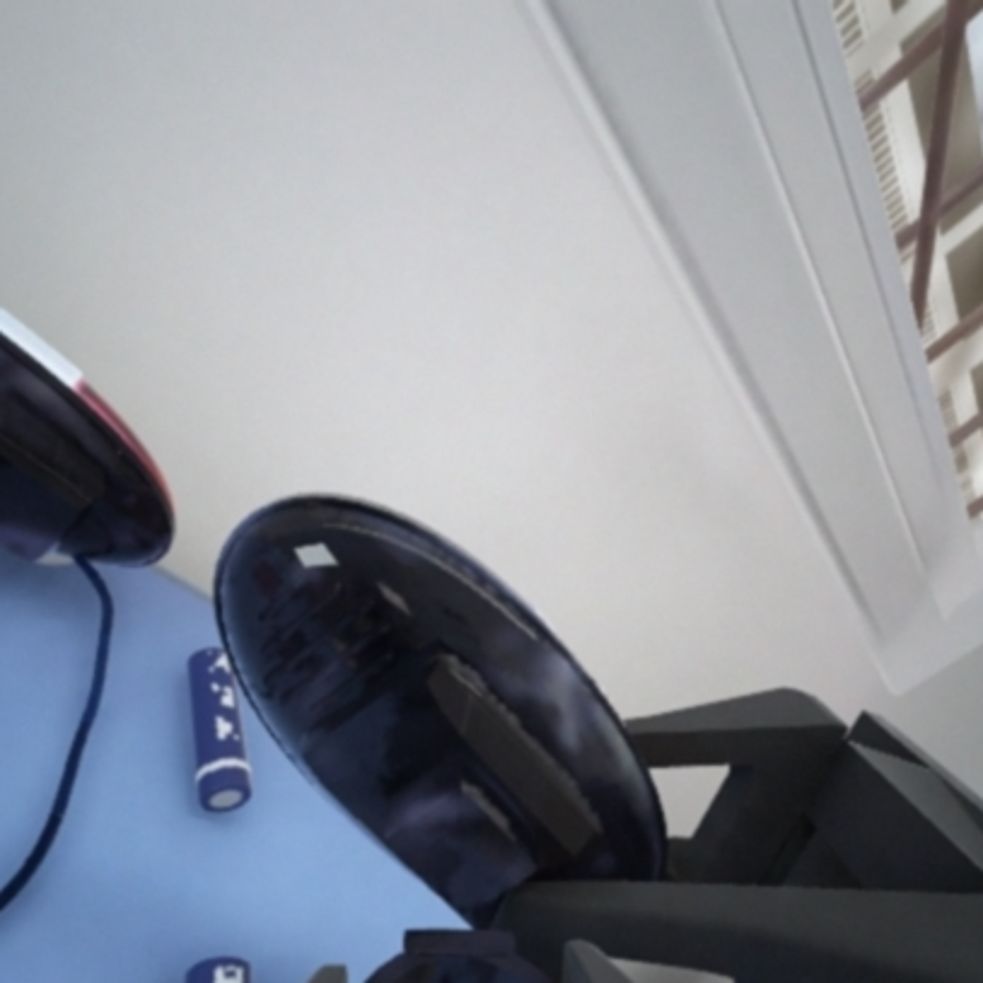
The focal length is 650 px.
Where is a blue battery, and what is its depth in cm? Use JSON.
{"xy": [206, 677], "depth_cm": 19.3}
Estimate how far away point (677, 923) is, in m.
0.100
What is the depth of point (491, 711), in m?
0.098
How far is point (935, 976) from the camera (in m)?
0.089
